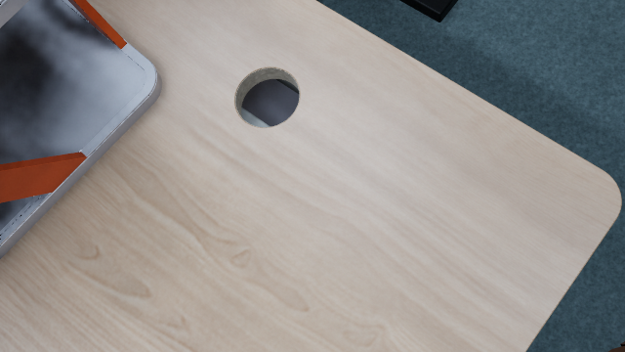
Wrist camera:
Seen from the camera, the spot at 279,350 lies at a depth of 18.8 inches.
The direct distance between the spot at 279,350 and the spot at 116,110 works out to 8.6 inches.
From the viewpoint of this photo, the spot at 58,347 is 19.7 inches away.
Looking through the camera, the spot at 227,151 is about 21.0 inches away.
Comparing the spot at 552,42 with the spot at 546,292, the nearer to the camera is the spot at 546,292.
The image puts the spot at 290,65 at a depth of 21.6 inches.
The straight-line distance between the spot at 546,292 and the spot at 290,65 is 9.6 inches.
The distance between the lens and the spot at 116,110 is 21.5 inches.
